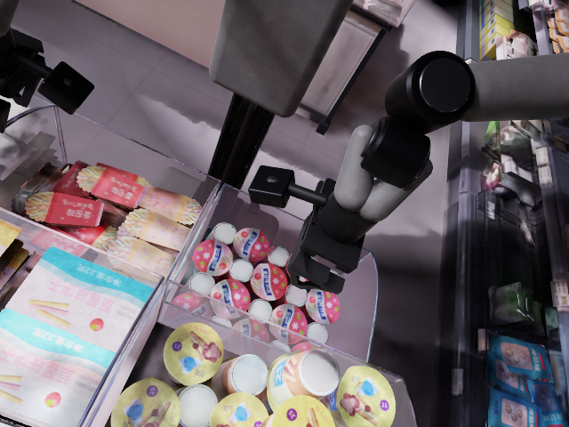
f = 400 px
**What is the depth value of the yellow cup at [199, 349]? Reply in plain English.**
The range from the camera to the yellow cup at [199, 349] is 0.48 metres.

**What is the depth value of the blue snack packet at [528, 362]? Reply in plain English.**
The range from the camera to the blue snack packet at [528, 362] is 1.45 metres.

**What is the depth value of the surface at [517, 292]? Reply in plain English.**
The range from the camera to the surface at [517, 292] is 1.55 metres.

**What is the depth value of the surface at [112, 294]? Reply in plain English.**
The range from the camera to the surface at [112, 294] is 0.43 metres.

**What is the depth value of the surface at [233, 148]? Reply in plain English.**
The range from the camera to the surface at [233, 148] is 1.01 metres.

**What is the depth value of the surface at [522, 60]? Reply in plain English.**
The range from the camera to the surface at [522, 60] is 0.36 metres.

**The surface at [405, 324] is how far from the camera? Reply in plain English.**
Looking through the camera, the surface at [405, 324] is about 1.68 metres away.

